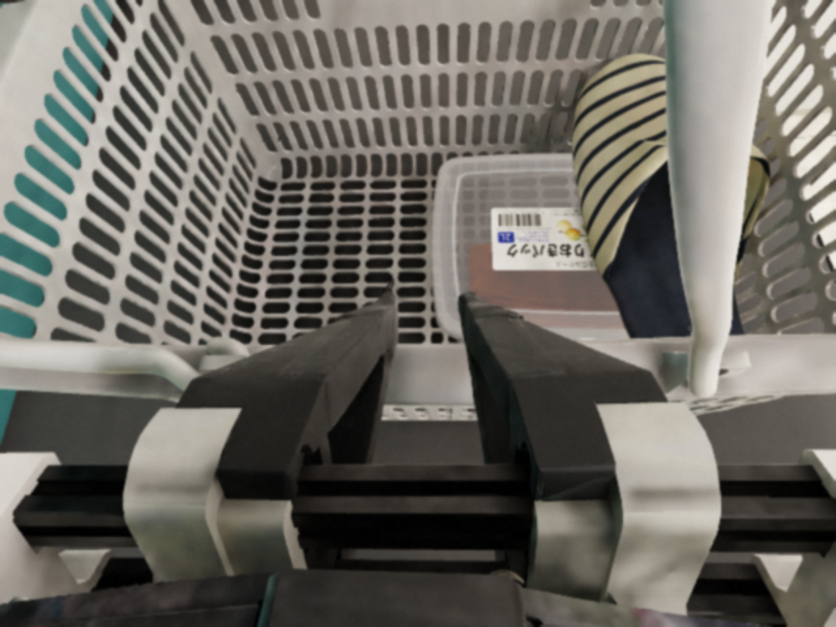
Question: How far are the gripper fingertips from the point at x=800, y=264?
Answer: 26.2 cm

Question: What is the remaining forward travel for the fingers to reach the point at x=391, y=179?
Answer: 35.4 cm

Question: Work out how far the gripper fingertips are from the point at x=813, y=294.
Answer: 43.7 cm

